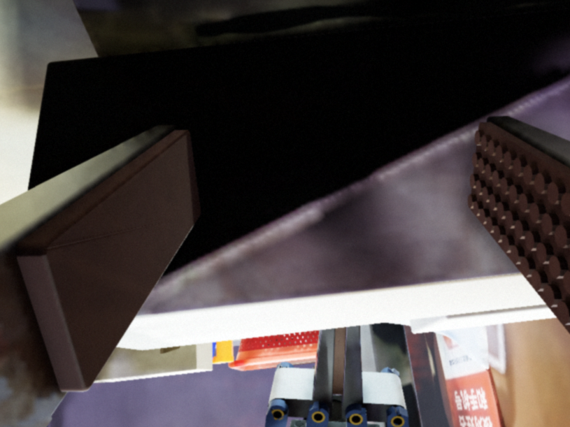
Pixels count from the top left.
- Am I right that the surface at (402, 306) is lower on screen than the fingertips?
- Yes
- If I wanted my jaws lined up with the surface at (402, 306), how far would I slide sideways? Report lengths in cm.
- Right: 2.2 centimetres
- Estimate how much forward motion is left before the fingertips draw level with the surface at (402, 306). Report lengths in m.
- Roughly 0.011 metres
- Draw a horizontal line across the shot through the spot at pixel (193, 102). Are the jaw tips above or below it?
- Below
